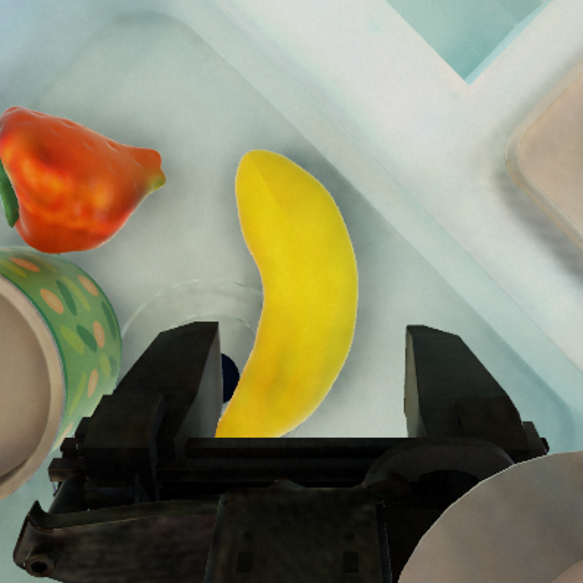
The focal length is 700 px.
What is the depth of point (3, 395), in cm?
17.6
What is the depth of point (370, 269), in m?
0.222
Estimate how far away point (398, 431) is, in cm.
23.0
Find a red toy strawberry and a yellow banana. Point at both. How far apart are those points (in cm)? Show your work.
Red toy strawberry: pixel (81, 210), depth ≈ 18.0 cm
Yellow banana: pixel (278, 378), depth ≈ 19.7 cm
Gap in the image plane ≈ 6.7 cm
Depth gap = 19.7 - 18.0 = 1.7 cm
Total distance = √(gap in the image plane² + depth gap²) = √(6.7² + 1.7²) = 6.9 cm
